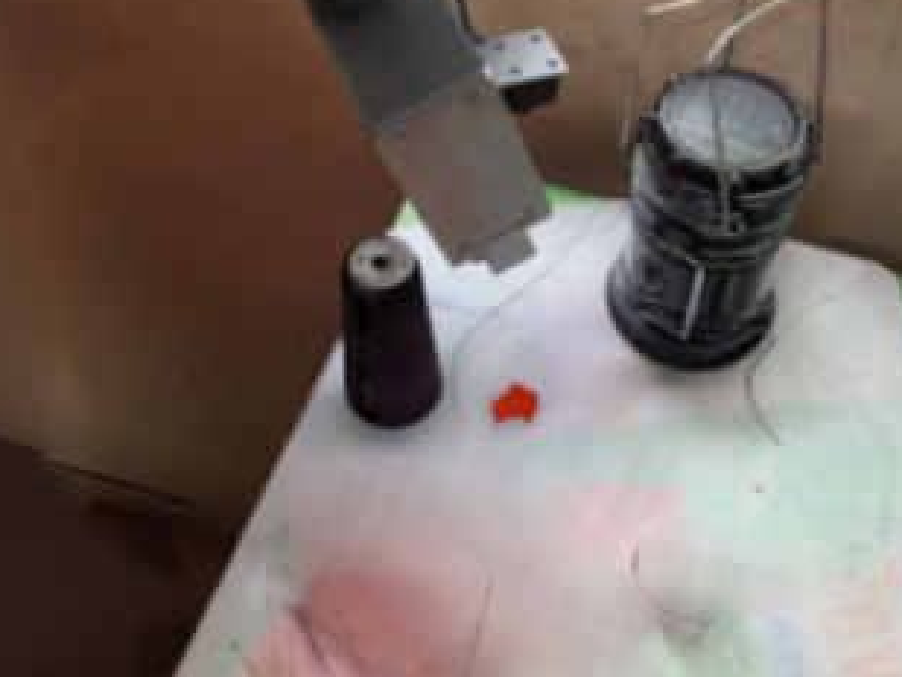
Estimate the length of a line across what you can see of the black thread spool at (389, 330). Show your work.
Physical size ≈ 4.3 cm
Opposite edges: (341, 334), (431, 328)
Size in the image = sqrt((431 - 341)^2 + (334 - 328)^2) = 90 px
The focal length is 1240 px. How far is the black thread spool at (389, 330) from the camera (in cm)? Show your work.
Depth = focal length * physical size / size in the image = 1240 * 4.3 / 90 = 59.2 cm
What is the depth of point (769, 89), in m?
0.587
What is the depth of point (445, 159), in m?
0.413
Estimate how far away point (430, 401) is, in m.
0.635
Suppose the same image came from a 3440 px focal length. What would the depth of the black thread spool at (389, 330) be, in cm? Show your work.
Depth = focal length * physical size / size in the image = 3440 * 4.3 / 90 = 164.4 cm
